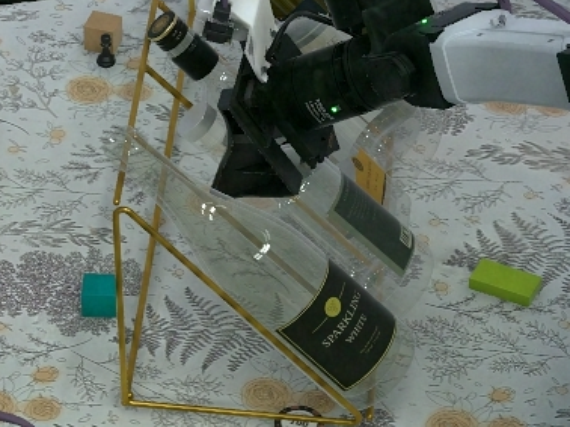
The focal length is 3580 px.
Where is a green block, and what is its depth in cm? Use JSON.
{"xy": [528, 287], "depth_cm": 288.6}
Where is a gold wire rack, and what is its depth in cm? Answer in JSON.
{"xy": [127, 383], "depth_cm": 281.0}
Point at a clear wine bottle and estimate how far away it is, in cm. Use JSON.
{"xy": [281, 291], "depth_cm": 270.8}
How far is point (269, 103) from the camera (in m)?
2.685
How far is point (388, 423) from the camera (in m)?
2.784
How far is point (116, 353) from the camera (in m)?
2.849
